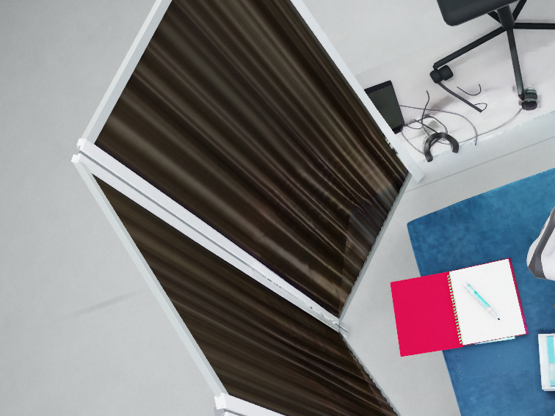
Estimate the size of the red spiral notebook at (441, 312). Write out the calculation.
True size ≈ 33.4 cm
Opposite edges: (395, 322), (519, 296)
Size in pixels = sqrt((519 - 395)^2 + (322 - 296)^2) = 127 px
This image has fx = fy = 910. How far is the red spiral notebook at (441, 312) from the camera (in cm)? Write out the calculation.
Depth = focal length * true size / size in pixels = 910 * 33.4 / 127 = 239.3 cm
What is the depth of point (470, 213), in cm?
252.3
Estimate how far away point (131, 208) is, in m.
1.98
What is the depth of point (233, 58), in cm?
221.7
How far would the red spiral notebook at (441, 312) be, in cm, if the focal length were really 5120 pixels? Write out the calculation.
Depth = focal length * true size / size in pixels = 5120 * 33.4 / 127 = 1346.5 cm
